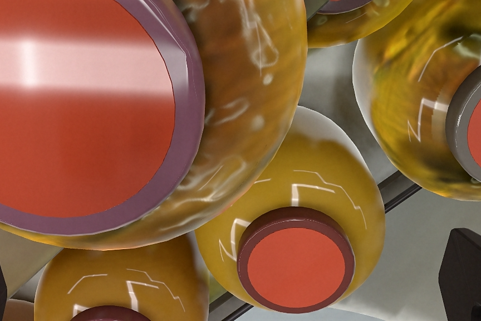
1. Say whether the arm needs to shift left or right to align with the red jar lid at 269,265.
right
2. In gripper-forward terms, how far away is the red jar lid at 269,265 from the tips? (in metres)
0.160
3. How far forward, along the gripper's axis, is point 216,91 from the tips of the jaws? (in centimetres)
4.5
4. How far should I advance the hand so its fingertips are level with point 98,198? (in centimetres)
2.8
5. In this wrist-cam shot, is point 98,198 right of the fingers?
No.
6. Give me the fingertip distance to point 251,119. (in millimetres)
49
